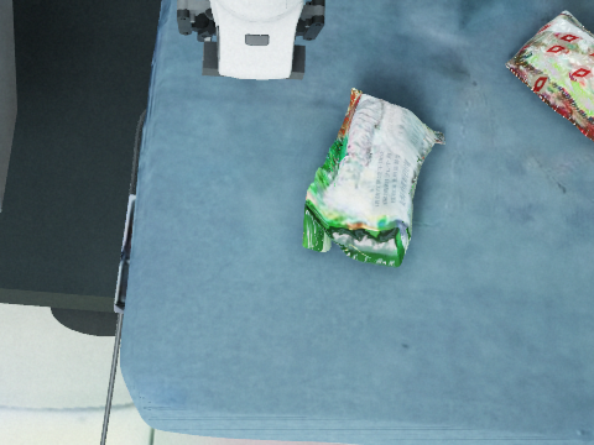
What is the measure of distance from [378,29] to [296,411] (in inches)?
17.32

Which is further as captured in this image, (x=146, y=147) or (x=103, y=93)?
(x=103, y=93)

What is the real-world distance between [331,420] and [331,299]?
0.12 m

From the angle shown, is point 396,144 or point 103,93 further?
point 103,93

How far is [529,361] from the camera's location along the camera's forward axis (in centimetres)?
207.4

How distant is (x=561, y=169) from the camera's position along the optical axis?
2192mm

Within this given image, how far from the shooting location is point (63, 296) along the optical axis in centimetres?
269.2

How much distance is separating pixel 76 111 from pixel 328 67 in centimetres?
66.8

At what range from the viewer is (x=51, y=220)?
274.1cm

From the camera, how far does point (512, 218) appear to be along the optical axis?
215.8 centimetres

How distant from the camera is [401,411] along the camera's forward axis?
2.04m

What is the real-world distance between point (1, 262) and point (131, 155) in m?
0.22

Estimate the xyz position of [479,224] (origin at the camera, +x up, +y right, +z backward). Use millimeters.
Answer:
(-2, 173, -2151)

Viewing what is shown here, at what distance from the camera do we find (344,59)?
7.359 feet

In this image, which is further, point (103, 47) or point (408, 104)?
point (103, 47)

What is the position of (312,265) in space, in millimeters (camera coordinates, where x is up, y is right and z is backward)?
(-40, 14, -2112)

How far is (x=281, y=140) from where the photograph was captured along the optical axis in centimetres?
218.5
